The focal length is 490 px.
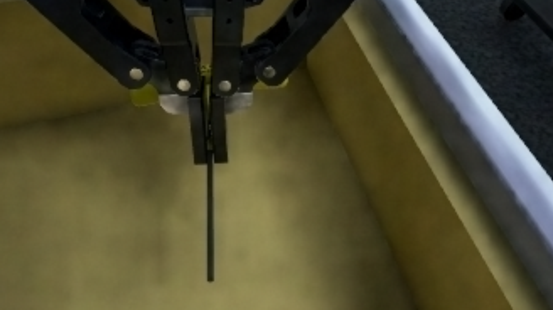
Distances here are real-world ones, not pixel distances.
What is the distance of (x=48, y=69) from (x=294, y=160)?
0.17m

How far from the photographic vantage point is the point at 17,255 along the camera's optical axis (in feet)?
0.97

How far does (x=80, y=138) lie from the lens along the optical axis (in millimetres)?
347

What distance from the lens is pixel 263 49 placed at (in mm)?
210

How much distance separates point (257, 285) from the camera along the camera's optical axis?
27.5cm

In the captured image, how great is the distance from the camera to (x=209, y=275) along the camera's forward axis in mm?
201

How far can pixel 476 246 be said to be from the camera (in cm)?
17.9

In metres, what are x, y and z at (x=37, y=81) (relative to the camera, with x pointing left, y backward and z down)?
(0.154, -0.334, -0.048)

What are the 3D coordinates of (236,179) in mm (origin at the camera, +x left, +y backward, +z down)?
(24, -320, 15)

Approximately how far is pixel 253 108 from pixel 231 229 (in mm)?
100

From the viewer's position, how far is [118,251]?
292 millimetres

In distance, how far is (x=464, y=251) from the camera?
0.19 metres

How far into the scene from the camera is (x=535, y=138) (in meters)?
1.03

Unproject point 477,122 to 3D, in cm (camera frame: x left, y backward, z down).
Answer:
(-8.2, -19.3, -1.3)

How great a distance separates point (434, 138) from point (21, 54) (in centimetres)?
25.4
